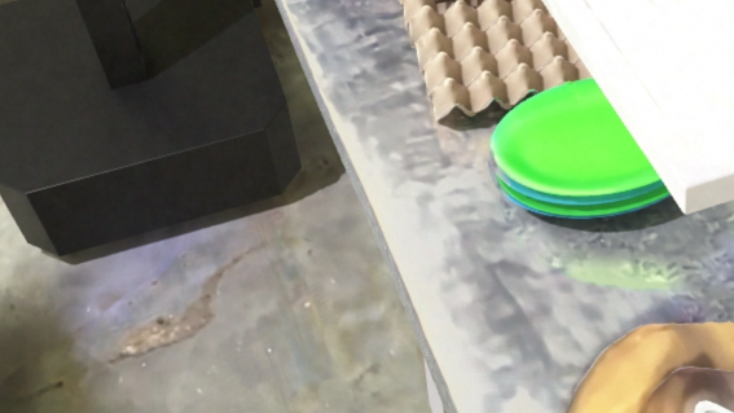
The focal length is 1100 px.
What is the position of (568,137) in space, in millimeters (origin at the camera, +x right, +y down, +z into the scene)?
(254, -87, 1372)

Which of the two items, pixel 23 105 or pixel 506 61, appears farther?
pixel 23 105

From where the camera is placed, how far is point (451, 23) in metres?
1.539

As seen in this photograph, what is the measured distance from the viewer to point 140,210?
7.748ft

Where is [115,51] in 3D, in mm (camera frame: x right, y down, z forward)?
(-514, -319, 2332)

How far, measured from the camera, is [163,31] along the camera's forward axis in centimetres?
250.6

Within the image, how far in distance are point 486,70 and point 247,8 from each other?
117.0 cm

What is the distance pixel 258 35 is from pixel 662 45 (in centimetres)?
149.2

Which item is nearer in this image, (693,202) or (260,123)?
(693,202)

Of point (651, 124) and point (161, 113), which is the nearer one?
point (651, 124)

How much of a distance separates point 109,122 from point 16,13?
448 millimetres

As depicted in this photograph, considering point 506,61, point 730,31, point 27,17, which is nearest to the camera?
point 730,31

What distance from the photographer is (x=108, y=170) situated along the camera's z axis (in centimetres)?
225.7

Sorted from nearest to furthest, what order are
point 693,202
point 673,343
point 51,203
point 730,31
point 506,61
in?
point 693,202, point 730,31, point 673,343, point 506,61, point 51,203

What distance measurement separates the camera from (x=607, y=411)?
1.128m

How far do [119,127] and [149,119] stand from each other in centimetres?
6.2

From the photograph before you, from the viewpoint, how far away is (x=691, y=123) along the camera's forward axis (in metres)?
1.024

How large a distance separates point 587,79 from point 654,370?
16.91 inches

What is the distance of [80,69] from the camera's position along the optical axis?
8.049ft

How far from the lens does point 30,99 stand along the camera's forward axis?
2409mm

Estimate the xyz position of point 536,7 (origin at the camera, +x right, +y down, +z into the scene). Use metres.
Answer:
(0.238, -0.280, 1.538)

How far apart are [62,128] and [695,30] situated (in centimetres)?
156.9

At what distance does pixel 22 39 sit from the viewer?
2533 millimetres
